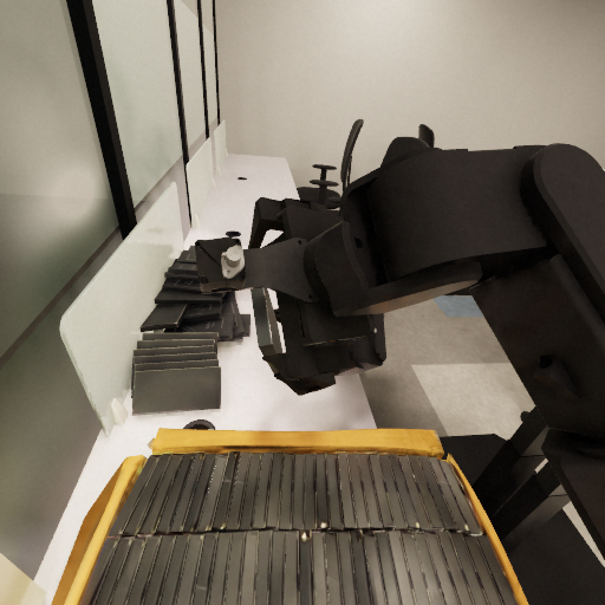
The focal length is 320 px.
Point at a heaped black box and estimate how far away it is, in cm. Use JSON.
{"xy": [174, 297], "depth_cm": 92.7}
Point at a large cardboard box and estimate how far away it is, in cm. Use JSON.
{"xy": [174, 442], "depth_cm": 43.9}
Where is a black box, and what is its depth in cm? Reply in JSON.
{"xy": [168, 394], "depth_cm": 70.6}
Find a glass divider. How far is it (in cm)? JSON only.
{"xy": [105, 308], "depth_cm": 61.8}
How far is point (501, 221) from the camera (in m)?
0.158
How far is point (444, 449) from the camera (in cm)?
119.2
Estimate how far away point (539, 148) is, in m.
0.173
